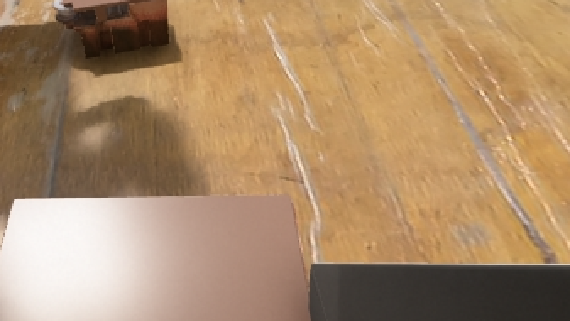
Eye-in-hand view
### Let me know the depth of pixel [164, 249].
It's about 99 mm away.

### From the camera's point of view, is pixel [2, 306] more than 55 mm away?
yes

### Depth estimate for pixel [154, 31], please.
Looks like 275 mm.

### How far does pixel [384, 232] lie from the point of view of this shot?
Looks like 217 mm.

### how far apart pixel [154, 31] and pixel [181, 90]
It comes to 41 mm.

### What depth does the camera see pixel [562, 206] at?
Its depth is about 236 mm.

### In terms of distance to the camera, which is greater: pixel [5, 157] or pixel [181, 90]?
pixel [181, 90]

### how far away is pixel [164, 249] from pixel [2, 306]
That's roughly 30 mm.

